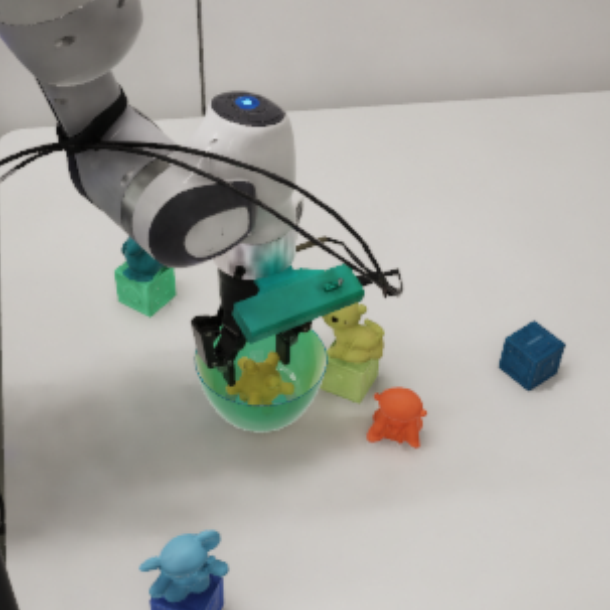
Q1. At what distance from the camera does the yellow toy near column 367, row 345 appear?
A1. 1217 mm from the camera.

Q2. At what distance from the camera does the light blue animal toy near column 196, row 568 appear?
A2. 938 mm from the camera.

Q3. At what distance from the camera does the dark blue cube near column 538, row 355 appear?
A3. 1253 mm from the camera.

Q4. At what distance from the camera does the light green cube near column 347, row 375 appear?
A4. 1234 mm from the camera.

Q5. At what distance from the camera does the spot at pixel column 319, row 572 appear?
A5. 1077 mm from the camera.

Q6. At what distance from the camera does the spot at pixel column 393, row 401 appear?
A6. 1162 mm from the camera.

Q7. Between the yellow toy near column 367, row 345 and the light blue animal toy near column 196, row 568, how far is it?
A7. Somewhere around 379 mm.

